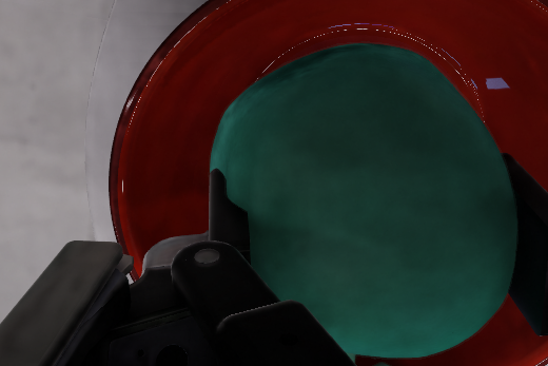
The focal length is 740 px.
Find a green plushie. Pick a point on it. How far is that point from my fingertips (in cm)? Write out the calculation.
Where the fingertips would meet: at (355, 193), depth ≈ 16.8 cm
Green plushie: at (404, 257), depth ≈ 13.3 cm
Forward = object depth − fingertip depth = 13.3 − 16.8 = -3.5 cm
Right of the fingertips ≈ 0.2 cm
Down from the fingertips ≈ 0.7 cm
Distance = √(forward² + right² + down²) = √((-3.5)² + 0.2² + 0.7²) = 3.6 cm
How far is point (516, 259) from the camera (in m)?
0.142
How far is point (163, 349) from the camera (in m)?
0.115
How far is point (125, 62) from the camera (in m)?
0.297
